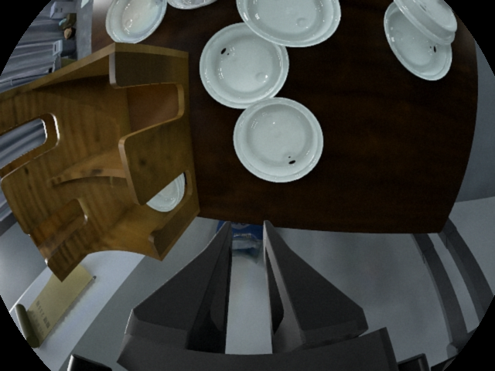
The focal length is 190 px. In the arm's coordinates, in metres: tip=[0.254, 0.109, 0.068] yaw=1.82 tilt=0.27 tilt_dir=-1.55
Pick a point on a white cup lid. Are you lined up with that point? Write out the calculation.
White cup lid: at (263, 155)
Where the gripper would land: (274, 160)
Offset right in the picture ≈ -0.013 m
Offset up in the picture ≈ 0.004 m
Picture right, in the arm's axes = (cos(yaw), sin(yaw)) = (cos(1.82), sin(1.82)) = (-0.247, 0.969)
Picture up, in the arm's axes = (-sin(yaw), cos(yaw)) = (-0.969, -0.247)
Move = offset right * picture right + offset up * picture up = -0.013 * (-0.247, 0.969) + 0.004 * (-0.969, -0.247) = (-0.001, -0.014) m
Target = tip + move = (0.254, 0.109) + (-0.001, -0.014) = (0.253, 0.095) m
Distance to move = sqrt((-0.001)^2 + (-0.014)^2) = 0.014 m
Lined up (within 0.02 m)? 0.014 < 0.02, so yes
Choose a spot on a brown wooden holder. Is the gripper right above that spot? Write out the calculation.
Brown wooden holder: at (69, 185)
Where the gripper would land: (274, 160)
Offset right in the picture ≈ -0.218 m
Offset up in the picture ≈ 0.005 m (measured parallel to the ground, though from here the point appears below the landing spot)
Picture right, in the arm's axes = (cos(yaw), sin(yaw)) = (cos(1.82), sin(1.82)) = (-0.247, 0.969)
Picture up, in the arm's axes = (-sin(yaw), cos(yaw)) = (-0.969, -0.247)
Move = offset right * picture right + offset up * picture up = -0.218 * (-0.247, 0.969) + 0.005 * (-0.969, -0.247) = (0.049, -0.212) m
Target = tip + move = (0.254, 0.109) + (0.049, -0.212) = (0.303, -0.103) m
Distance to move = sqrt(0.049^2 + (-0.212)^2) = 0.218 m
Lined up (within 0.02 m)? 0.218 >= 0.02, so no
